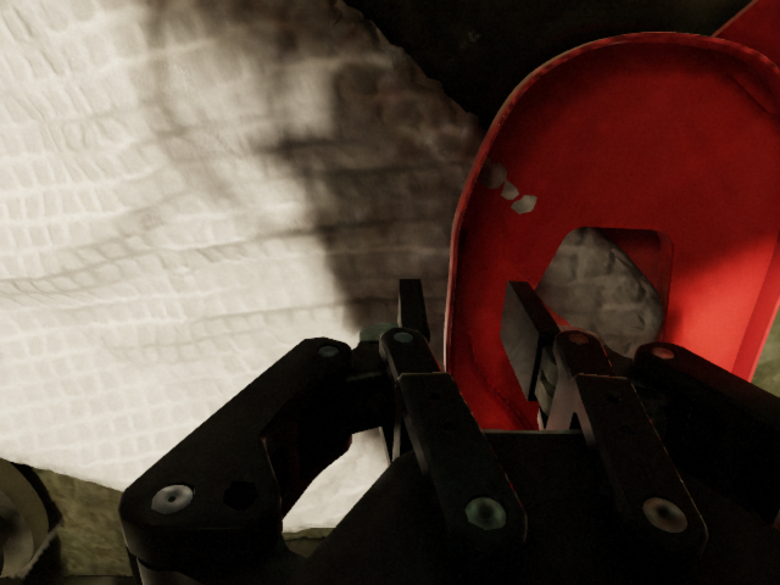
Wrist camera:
Query: What vertical correction in the tool frame aligns the tool tip with point (x=276, y=43)?
Result: Nudge it 80 millimetres up.
Query: Before approaching point (x=343, y=42), how far must I move horizontally and vertically to be lined up?
Result: Just 37 millimetres left and 80 millimetres up.
Query: How much space is there between your fingertips and point (x=118, y=432)?
Result: Approximately 232 millimetres.
Query: To center the gripper on point (x=276, y=43), go left or right?
Result: My answer: left.
